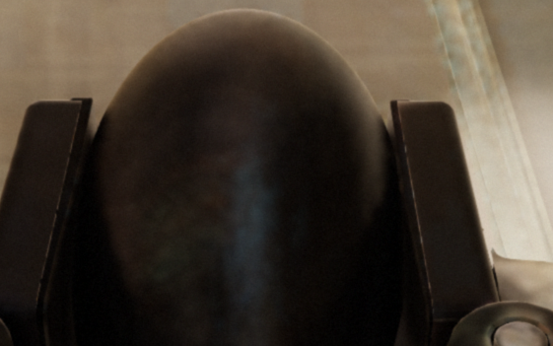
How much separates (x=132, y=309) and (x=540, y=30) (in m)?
0.14

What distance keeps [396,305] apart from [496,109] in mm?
107

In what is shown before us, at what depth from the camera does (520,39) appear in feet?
0.86

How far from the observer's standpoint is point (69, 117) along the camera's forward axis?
160 mm

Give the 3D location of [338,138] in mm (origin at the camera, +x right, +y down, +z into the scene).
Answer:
(6, -3, 149)

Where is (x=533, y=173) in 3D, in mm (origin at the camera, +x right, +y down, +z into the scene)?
(42, 0, 246)

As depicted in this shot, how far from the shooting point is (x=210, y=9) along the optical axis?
9.88 inches

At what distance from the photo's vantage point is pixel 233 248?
0.14m

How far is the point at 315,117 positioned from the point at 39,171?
28 mm

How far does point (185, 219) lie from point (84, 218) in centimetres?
1.4

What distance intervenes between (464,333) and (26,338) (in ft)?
0.13

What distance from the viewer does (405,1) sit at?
25.2cm

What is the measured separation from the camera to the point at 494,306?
13.1cm

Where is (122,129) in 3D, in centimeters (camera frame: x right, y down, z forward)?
(-1.5, -0.4, 15.2)

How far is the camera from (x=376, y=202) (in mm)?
149

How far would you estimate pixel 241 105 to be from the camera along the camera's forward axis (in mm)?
148

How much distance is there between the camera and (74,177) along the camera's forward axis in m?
0.15
